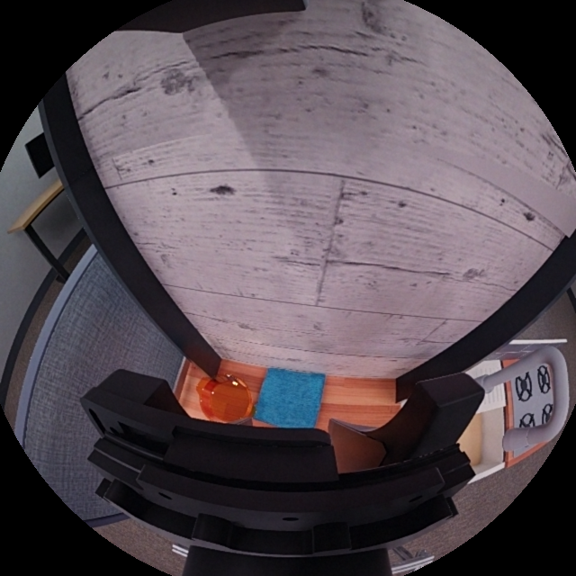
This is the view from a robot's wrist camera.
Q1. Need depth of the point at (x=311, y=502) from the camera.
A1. roughly 18 millimeters

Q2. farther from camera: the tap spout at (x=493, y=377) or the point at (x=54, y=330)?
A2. the tap spout at (x=493, y=377)

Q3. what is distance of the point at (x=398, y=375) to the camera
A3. roughly 318 millimeters

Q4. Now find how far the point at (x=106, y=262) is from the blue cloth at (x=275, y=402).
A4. roughly 303 millimeters

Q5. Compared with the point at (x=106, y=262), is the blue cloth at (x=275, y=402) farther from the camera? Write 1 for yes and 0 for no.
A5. 1

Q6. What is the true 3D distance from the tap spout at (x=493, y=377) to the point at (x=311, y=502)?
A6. roughly 421 millimeters

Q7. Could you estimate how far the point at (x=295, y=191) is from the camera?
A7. roughly 90 millimeters

